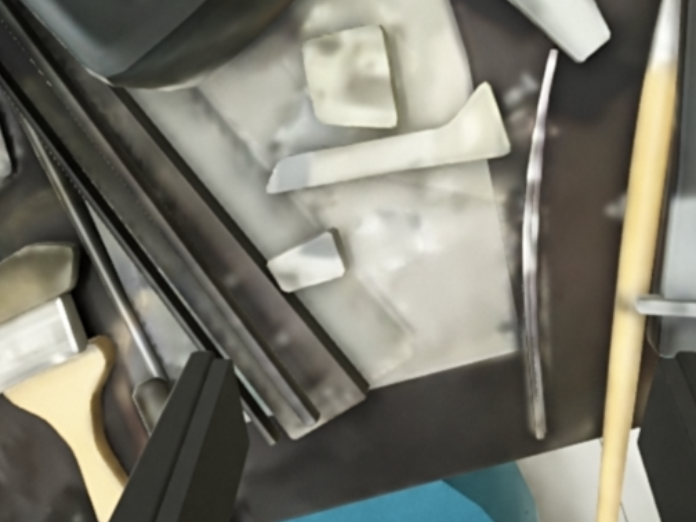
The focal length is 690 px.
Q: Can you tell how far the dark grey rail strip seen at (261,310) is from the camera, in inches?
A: 13.1 in.
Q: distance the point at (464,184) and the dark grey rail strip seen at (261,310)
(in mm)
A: 111 mm.
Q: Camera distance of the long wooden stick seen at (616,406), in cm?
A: 30.9 cm.
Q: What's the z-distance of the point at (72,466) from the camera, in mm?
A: 389 mm.
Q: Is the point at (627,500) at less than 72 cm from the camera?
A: No.
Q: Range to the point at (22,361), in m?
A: 0.359 m.
